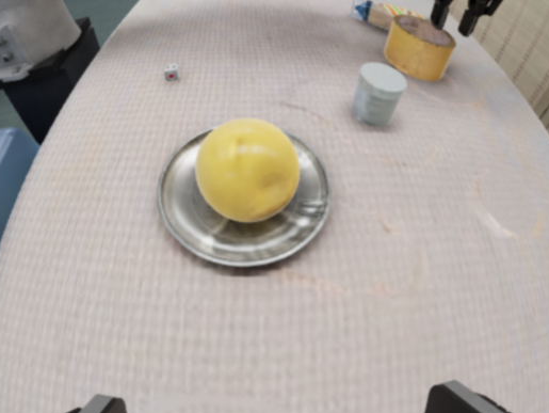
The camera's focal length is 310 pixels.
What's the length of the vector from pixel [506, 267] to the small round container located at [371, 111] (centimetres)?
20.0

distance camera pixel [243, 354]
Measure in centimetres.
18.6

Measure how far pixel [194, 127] and the yellow pear located at [248, 173] are from each other. Measure in centimetres.
13.7

What's the z-distance of the yellow pear located at [248, 173] from the camera (centimetres)?
18.2

What's the depth to the small round container located at [371, 111] (centimetres)?
28.9

For pixel [278, 72] and pixel [194, 127], which is farther from the camera?
pixel [278, 72]

How far is pixel [445, 270] from where the picture was taken (centimetres)?
22.6

